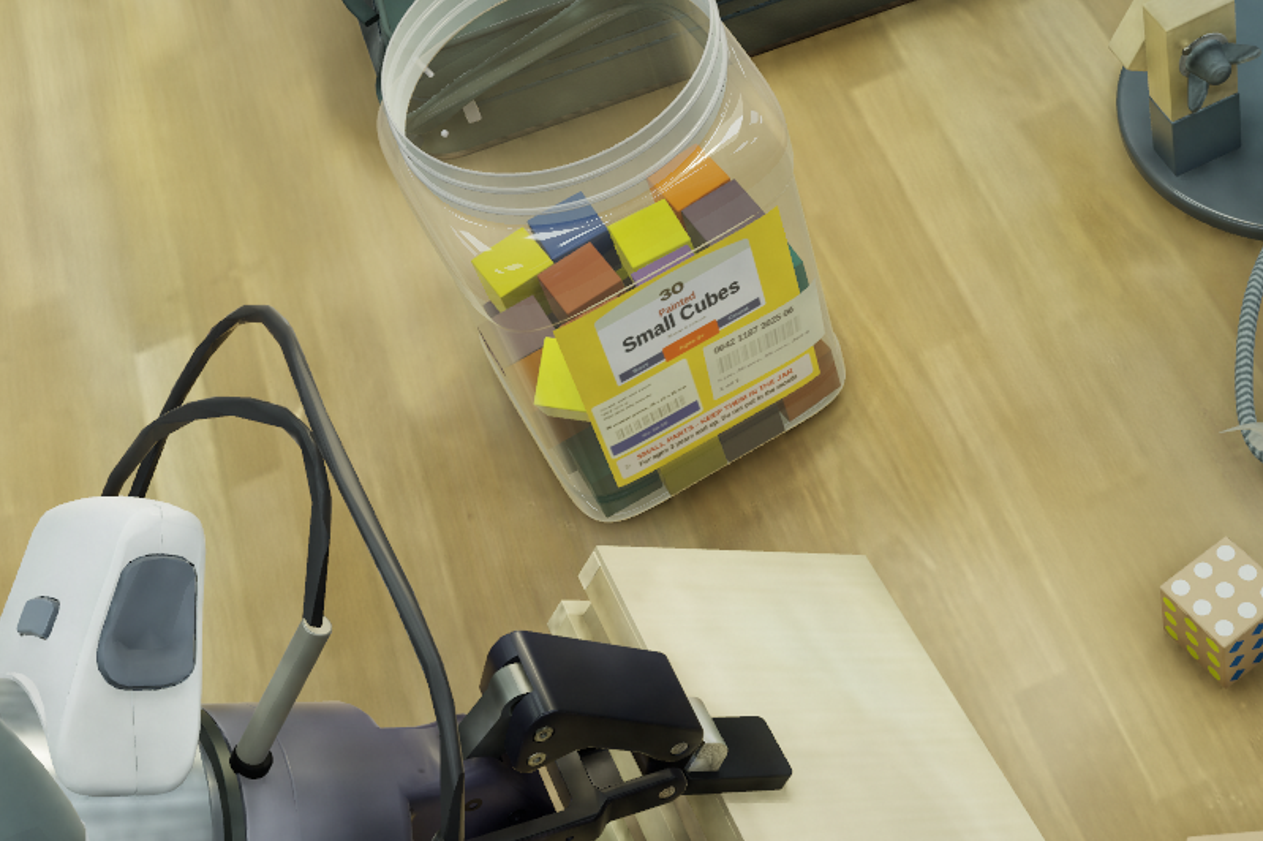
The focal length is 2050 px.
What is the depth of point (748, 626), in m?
0.631
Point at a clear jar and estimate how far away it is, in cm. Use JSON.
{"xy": [530, 84], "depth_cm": 76.8}
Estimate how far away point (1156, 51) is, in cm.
76.5
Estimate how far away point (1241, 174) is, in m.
0.799
